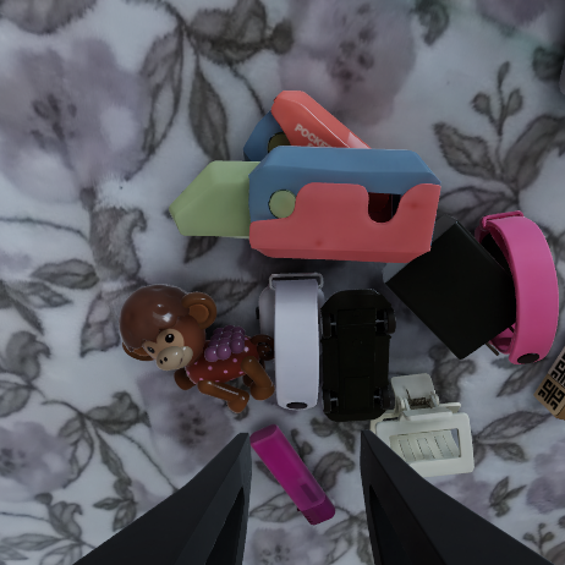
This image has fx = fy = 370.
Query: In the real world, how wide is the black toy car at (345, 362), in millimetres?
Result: 33 mm
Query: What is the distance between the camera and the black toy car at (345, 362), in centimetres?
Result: 18.2 cm
